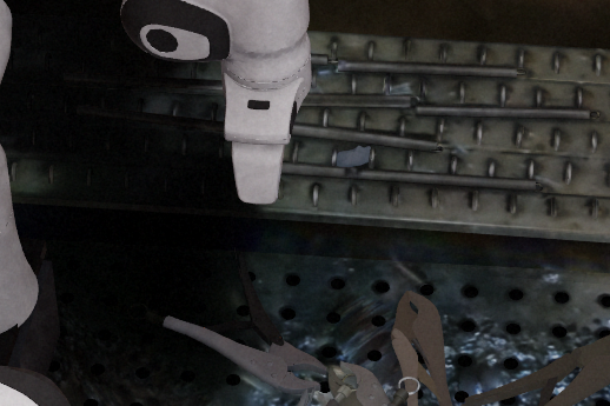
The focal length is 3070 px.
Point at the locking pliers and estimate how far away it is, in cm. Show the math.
Location: (419, 334)
Opposite edges: (395, 352), (443, 346)
Size in pixels = sqrt((443 - 395)^2 + (352 - 346)^2) = 48 px
Physical size ≈ 5.4 cm
Depth = focal length * physical size / size in pixels = 3070 * 5.4 / 48 = 345.4 cm
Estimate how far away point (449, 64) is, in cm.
363.9
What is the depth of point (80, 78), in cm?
366.7
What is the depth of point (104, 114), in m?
3.627
